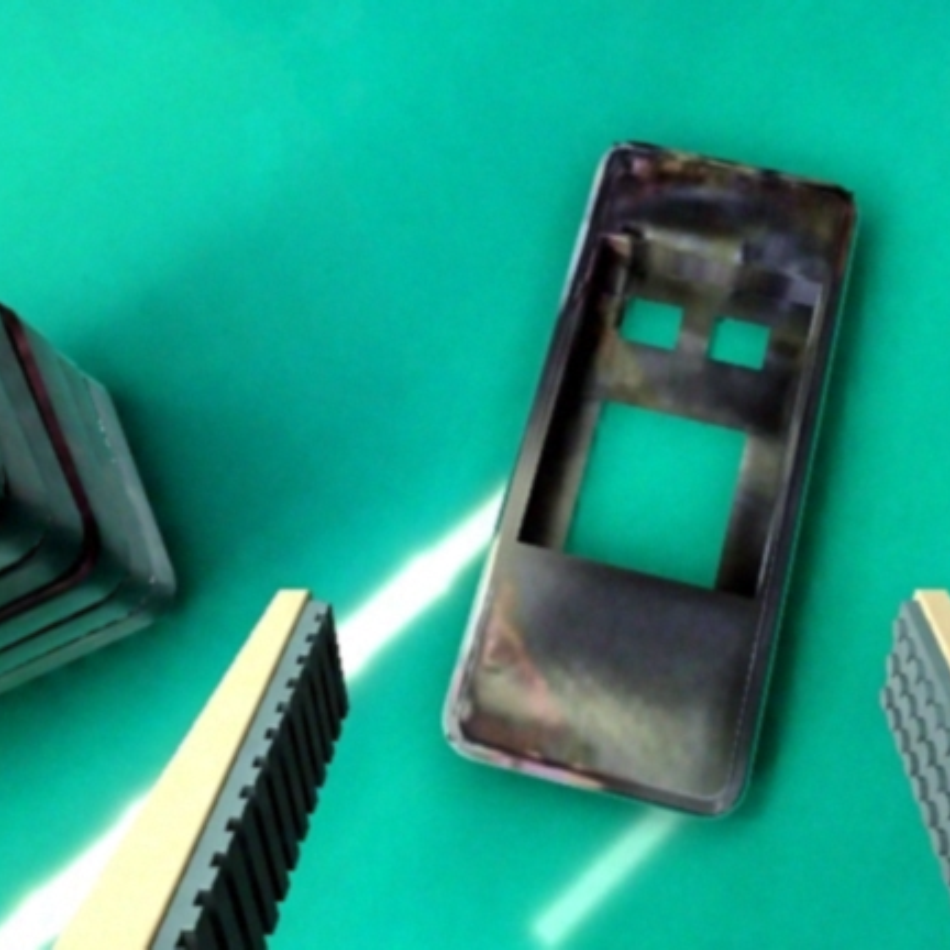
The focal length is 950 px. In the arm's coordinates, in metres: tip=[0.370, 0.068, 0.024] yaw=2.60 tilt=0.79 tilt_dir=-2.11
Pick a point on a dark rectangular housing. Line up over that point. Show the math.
Dark rectangular housing: at (654, 700)
Going straight down, the gripper lands at: (612, 622)
Error right in the picture ≈ 0.007 m
Error up in the picture ≈ -0.014 m
Picture right, in the arm's axes = (cos(yaw), sin(yaw)) = (cos(2.60), sin(2.60)) = (-0.857, 0.516)
Picture up, in the arm's axes = (-sin(yaw), cos(yaw)) = (-0.516, -0.857)
Move = error right × picture right + error up × picture up = 0.007 × (-0.857, 0.516) + (-0.014) × (-0.516, -0.857) = (0.001, 0.016) m
New position = tip + move = (0.370, 0.068) + (0.001, 0.016) = (0.371, 0.084) m
Distance to move = √(0.001² + 0.016²) = 0.016 m
Already lined up (within 0.02 m)? 0.016 < 0.02, so yes
